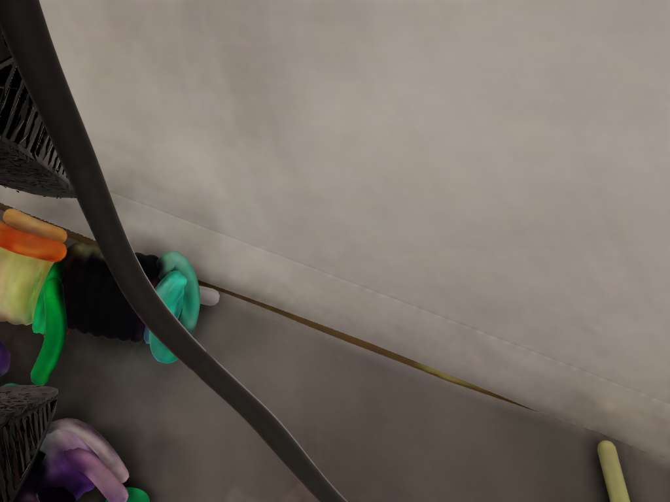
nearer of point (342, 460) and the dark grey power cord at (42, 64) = dark grey power cord at (42, 64)
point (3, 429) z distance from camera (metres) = 0.155
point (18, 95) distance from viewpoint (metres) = 0.151
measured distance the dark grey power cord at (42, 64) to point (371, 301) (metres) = 0.220
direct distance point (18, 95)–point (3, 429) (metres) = 0.067
